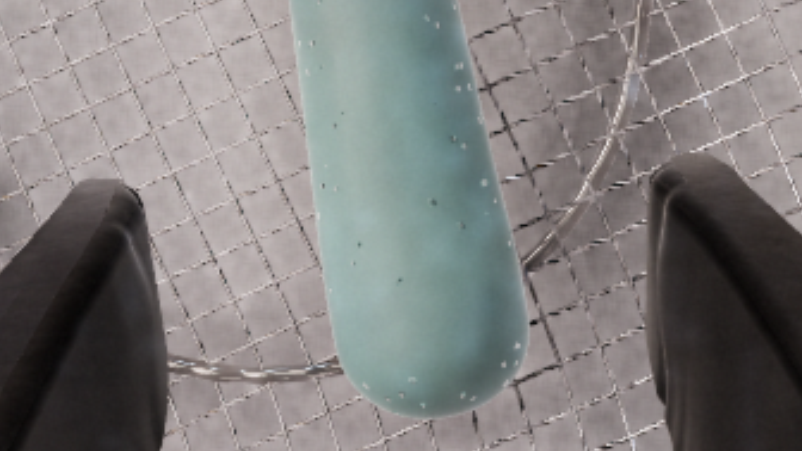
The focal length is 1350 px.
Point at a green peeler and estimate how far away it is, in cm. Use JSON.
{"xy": [414, 113], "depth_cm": 15.7}
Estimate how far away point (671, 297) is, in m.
0.117
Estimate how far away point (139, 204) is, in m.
0.122
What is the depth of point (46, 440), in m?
0.090
